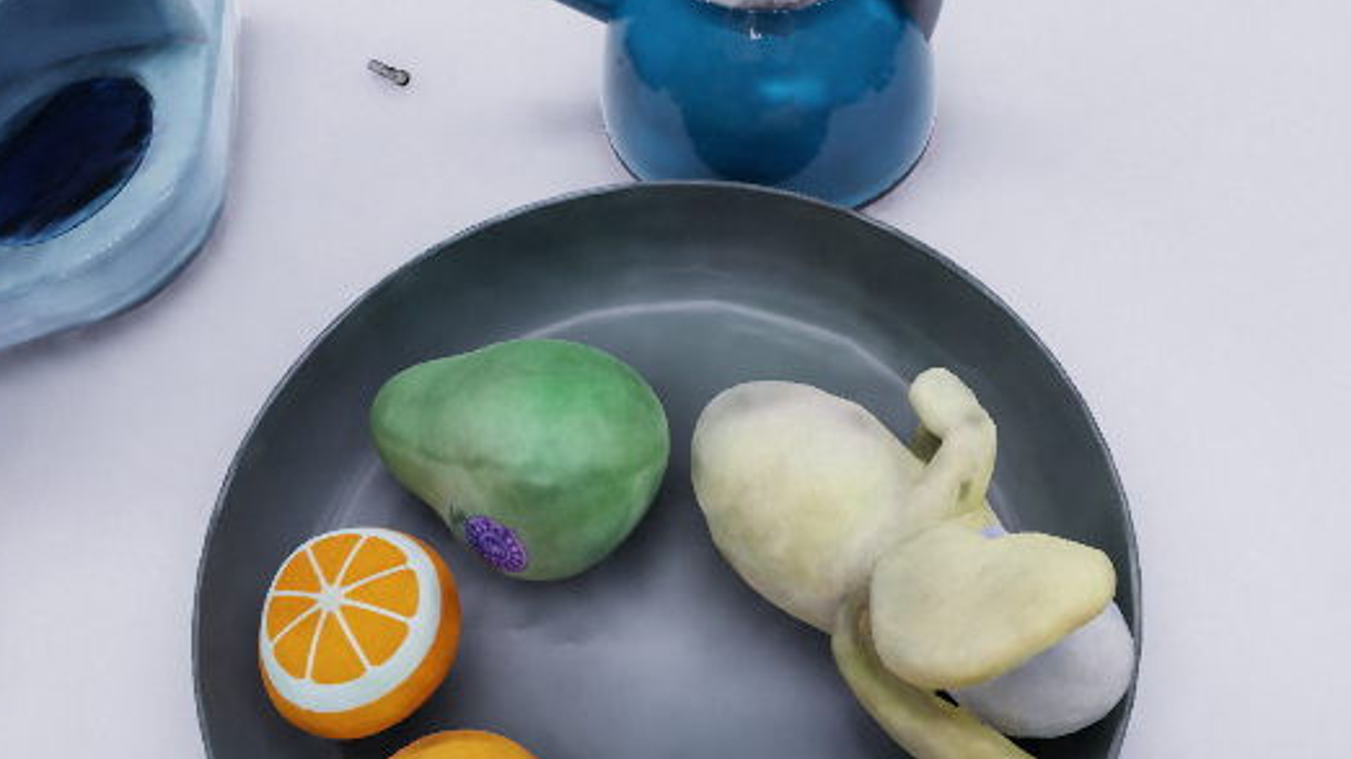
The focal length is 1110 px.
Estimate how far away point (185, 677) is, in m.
0.31
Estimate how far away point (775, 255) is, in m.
0.34
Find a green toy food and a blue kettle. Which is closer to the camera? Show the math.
Green toy food: at (487, 426), depth: about 27.1 cm
Blue kettle: at (751, 102), depth: about 33.5 cm
Depths: 27.1 < 33.5
Answer: green toy food
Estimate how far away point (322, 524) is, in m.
0.32
